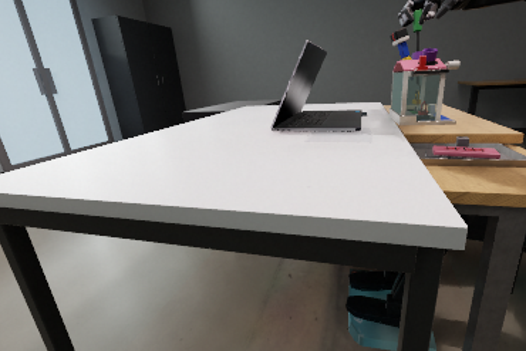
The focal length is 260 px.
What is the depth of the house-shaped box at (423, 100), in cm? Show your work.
True size ≈ 17.1 cm
Opposite edges: (422, 124), (426, 61)
Size in the image = √((426 − 422)² + (124 − 61)²) = 63 px
Distance from the camera = focal length × true size / size in the image = 260 × 17.1 / 63 = 70.6 cm
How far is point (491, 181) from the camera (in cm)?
42.1
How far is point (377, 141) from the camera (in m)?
0.582
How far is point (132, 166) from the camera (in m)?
0.496
